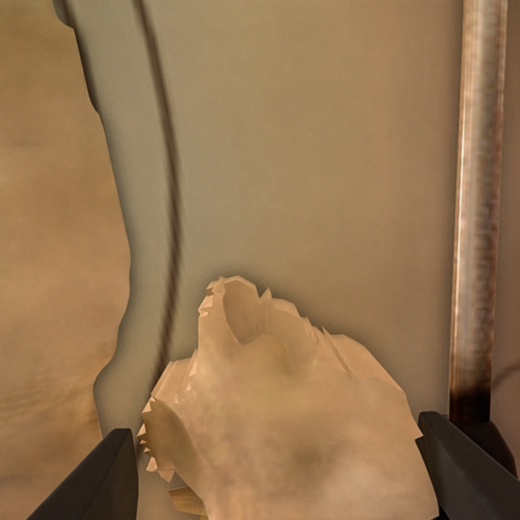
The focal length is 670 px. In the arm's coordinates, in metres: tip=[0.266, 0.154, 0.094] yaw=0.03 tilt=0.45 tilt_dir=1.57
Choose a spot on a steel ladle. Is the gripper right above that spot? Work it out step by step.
Steel ladle: at (475, 402)
Spot straight below the gripper: (270, 408)
Offset right in the picture ~ 0.038 m
Offset up in the picture ~ 0.004 m
Picture right, in the arm's axes = (cos(yaw), sin(yaw)) = (cos(0.03), sin(0.03)) = (1.000, 0.030)
Picture up, in the arm's axes = (-sin(yaw), cos(yaw)) = (-0.030, 1.000)
Move = offset right * picture right + offset up * picture up = 0.038 * (1.000, 0.030) + 0.004 * (-0.030, 1.000) = (0.038, 0.005) m
Goal = tip + move = (0.266, 0.154) + (0.038, 0.005) = (0.304, 0.159) m
Length of the move = sqrt(0.038**2 + 0.005**2) = 0.038 m
Lined up (within 0.02 m)? 0.038 >= 0.02, so no
